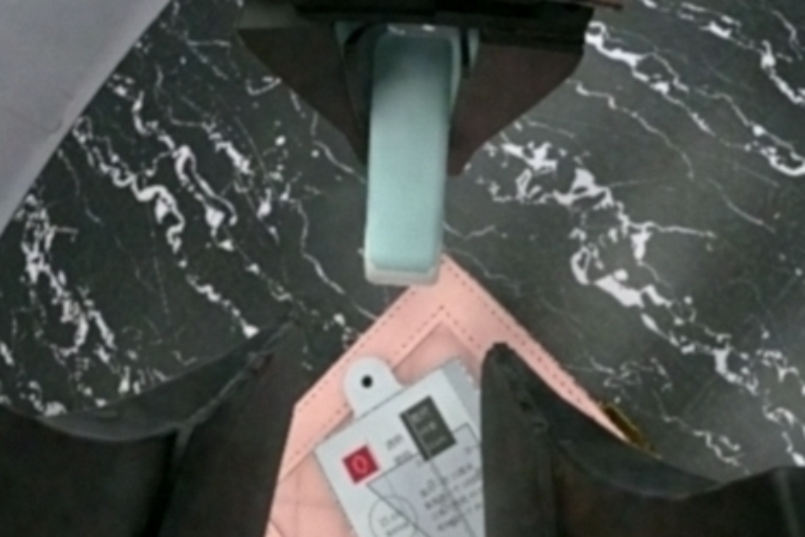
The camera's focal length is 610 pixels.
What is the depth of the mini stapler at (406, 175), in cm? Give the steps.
Real size ≈ 6.8 cm
Edge pixels: (400, 285), (415, 34)
Apparent size = √((415 − 400)² + (285 − 34)²) = 251 px
Depth = focal length × real size ÷ apparent size = 610 × 6.8 ÷ 251 = 16.5 cm
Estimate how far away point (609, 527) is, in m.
0.064
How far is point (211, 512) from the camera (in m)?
0.086
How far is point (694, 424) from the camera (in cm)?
31.3
